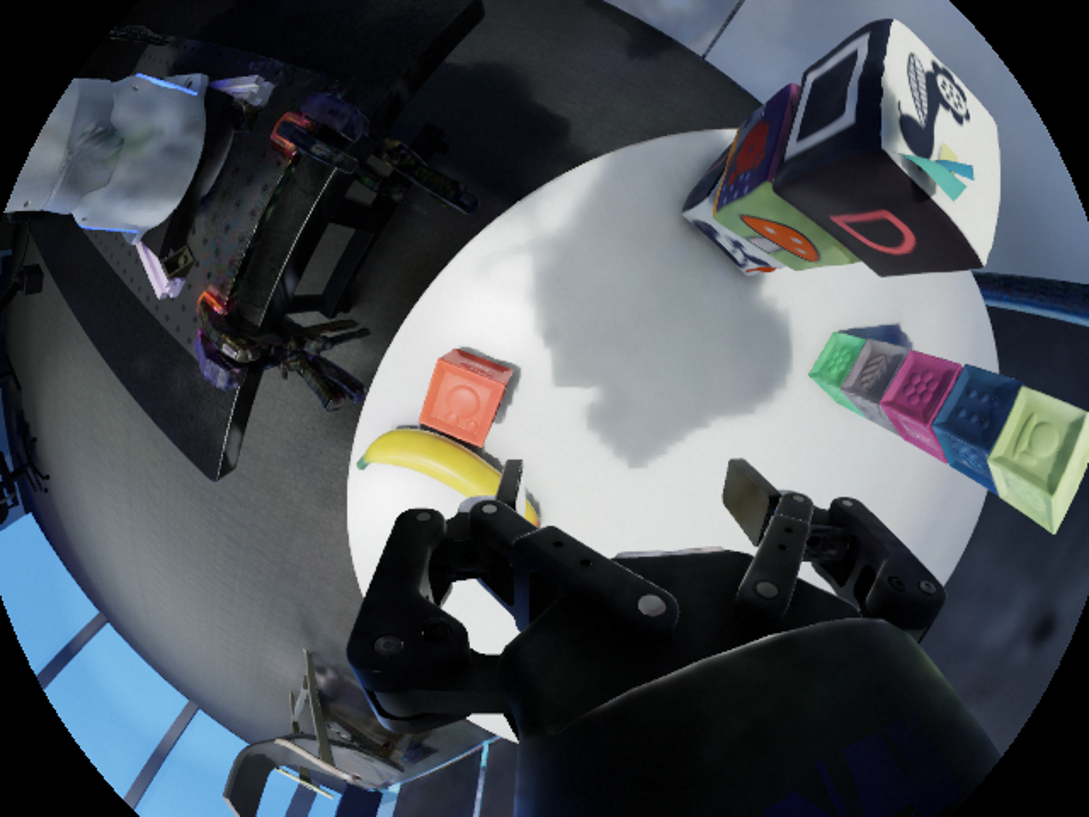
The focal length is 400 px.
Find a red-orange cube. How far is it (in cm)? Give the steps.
Location: (458, 390)
Edges: (430, 382), (498, 408)
Size in the image = sqrt((498 - 430)^2 + (408 - 382)^2) = 73 px
Actual size ≈ 5.4 cm
Depth = focal length * actual size / size in the image = 400 * 5.4 / 73 = 29.6 cm
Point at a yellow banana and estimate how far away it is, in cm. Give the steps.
Location: (451, 457)
Edges: (427, 476), (438, 434)
Size in the image = sqrt((438 - 427)^2 + (476 - 434)^2) = 43 px
Actual size ≈ 3.8 cm
Depth = focal length * actual size / size in the image = 400 * 3.8 / 43 = 35.3 cm
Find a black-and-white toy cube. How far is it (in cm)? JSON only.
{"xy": [868, 116], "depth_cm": 7.2}
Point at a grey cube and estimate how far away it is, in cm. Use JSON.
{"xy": [873, 366], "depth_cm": 24.5}
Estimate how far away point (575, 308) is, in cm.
31.8
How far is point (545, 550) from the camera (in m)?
0.09
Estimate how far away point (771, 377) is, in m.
0.33
